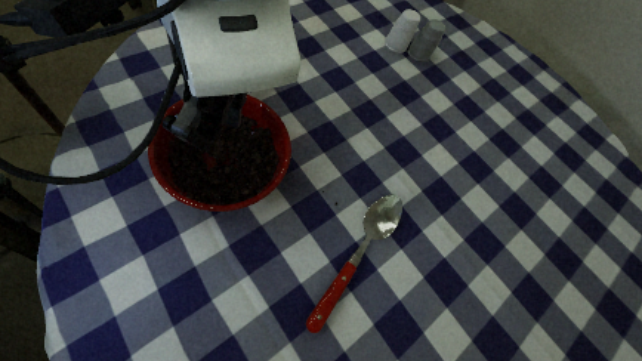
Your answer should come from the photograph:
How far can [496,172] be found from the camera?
54.9 cm

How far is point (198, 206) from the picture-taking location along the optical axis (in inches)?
13.92

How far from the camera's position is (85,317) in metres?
0.338

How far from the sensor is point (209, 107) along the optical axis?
10.78 inches

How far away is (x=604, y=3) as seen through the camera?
2.422 feet

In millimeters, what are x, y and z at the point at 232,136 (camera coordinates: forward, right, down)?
(450, -122, -64)

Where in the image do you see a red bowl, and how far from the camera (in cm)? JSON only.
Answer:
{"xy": [259, 111], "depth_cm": 43.1}

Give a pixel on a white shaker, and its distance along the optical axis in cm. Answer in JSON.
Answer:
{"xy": [394, 43], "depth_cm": 60.1}

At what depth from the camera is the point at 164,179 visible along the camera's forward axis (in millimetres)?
357

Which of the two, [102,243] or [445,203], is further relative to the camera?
[445,203]

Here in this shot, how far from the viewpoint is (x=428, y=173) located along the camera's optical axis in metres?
0.515

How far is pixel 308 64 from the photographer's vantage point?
0.550 metres

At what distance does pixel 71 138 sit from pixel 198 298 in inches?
10.02

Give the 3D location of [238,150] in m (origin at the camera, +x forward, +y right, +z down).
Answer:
(0.442, -0.112, -0.045)

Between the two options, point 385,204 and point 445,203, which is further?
point 445,203

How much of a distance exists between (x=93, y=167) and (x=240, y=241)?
0.655 feet

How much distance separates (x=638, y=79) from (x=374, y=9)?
556 mm

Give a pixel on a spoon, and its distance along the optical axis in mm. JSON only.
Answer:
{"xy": [374, 227], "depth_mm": 456}

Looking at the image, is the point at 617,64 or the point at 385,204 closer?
the point at 385,204

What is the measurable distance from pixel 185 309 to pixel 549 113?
2.218 ft
